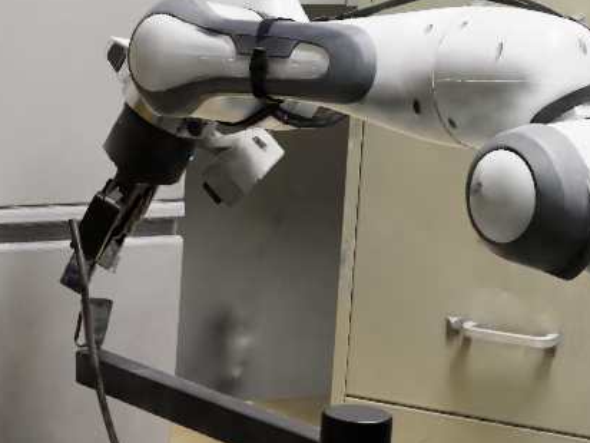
- From the camera's point of view, is the spot at (13, 327) or the spot at (523, 33) farther away?
= spot at (13, 327)
- In terms of distance from the camera, does the spot at (371, 39) exceed the spot at (363, 323)?
= no
- Tell me the distance from the viewpoint to the spot at (337, 359). Give it in m. A rough figure will do. Leave out the unit.
= 3.0
- Judging from the image, how far is the spot at (139, 43) from the spot at (337, 359) (m)? A rough figure will do. Leave out the unit.
= 0.7
- Tell me how far into the scene the spot at (358, 372) sits, measured from the camera. Give it in m. A rough figure will do. Leave out the unit.
= 3.0
- How far apart, point to point, are the spot at (358, 372) and the spot at (523, 33) (m)? A rough figure will do. Leave out the unit.
= 0.9
- How far from the camera would you say the spot at (139, 43) is (m)? A rough figure will do. Leave out the unit.
= 2.4
